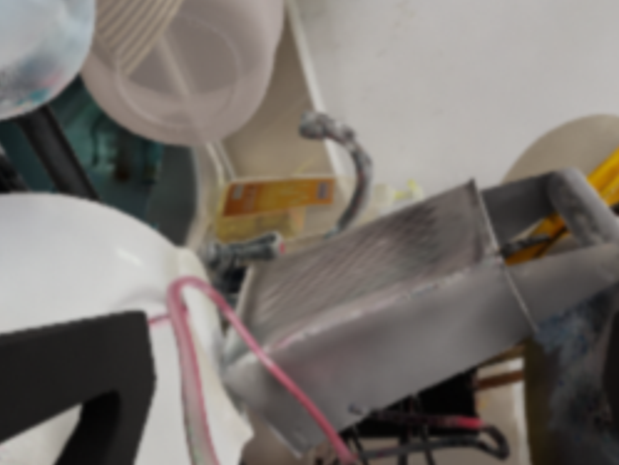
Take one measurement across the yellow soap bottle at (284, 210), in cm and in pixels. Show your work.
Real size: about 8.6 cm
Edge pixels: (283, 176), (286, 240)
Apparent size = sqrt((286 - 283)^2 + (240 - 176)^2) = 64 px
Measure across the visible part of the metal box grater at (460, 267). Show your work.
Real size: about 14.5 cm
Edge pixels: (271, 360), (602, 199)
Apparent size = sqrt((602 - 271)^2 + (360 - 199)^2) = 368 px
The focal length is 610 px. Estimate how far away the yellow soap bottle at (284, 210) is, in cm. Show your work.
Depth = focal length * real size / apparent size = 610 * 8.6 / 64 = 82.0 cm
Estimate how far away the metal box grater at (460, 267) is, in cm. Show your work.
Depth = focal length * real size / apparent size = 610 * 14.5 / 368 = 24.0 cm
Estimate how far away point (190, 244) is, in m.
0.733
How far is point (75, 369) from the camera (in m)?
0.075
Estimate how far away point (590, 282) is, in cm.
22.9
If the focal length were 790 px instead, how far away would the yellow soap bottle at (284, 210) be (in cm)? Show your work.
Depth = focal length * real size / apparent size = 790 * 8.6 / 64 = 106.2 cm
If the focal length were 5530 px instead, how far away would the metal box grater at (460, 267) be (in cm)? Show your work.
Depth = focal length * real size / apparent size = 5530 * 14.5 / 368 = 217.9 cm
